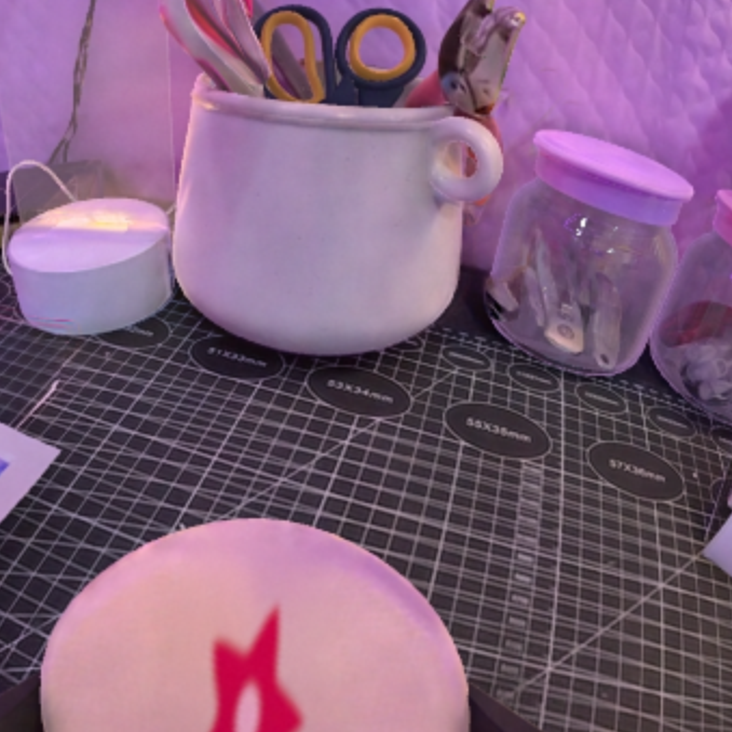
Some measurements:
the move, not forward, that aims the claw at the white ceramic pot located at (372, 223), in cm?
4.7 centimeters right and 9.1 centimeters up.
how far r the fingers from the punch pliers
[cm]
About 23.0 centimeters straight-line.
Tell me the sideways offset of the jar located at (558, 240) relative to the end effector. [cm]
Just about 14.8 centimeters right.
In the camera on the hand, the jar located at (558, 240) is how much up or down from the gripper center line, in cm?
Jog 9.1 centimeters up.
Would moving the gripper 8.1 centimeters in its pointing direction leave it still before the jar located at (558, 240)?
Yes
